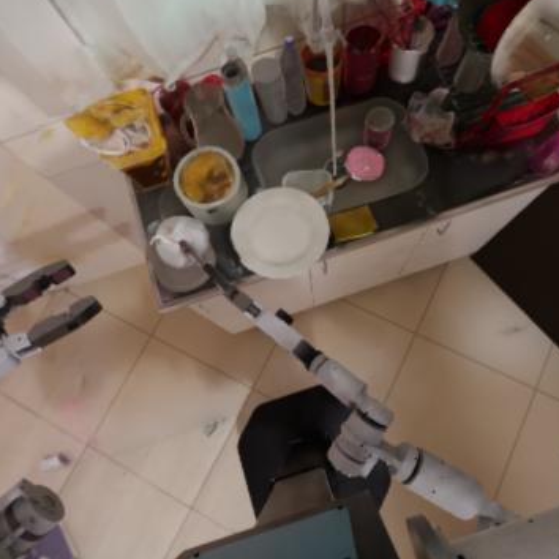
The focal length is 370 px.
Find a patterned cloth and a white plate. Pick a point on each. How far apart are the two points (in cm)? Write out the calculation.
Patterned cloth: pixel (436, 127), depth ≈ 101.3 cm
White plate: pixel (283, 242), depth ≈ 97.1 cm
Gap across the image ≈ 52.2 cm
Depth gap = 101.3 - 97.1 = 4.2 cm
Straight-line distance = √(gap across the image² + depth gap²) = √(52.2² + 4.2²) = 52.4 cm
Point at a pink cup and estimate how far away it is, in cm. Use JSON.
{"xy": [378, 119], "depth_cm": 111.5}
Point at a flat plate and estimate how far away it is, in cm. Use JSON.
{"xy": [540, 21], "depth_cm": 75.7}
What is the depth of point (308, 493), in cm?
70.4
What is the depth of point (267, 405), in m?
1.450
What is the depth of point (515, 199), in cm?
117.4
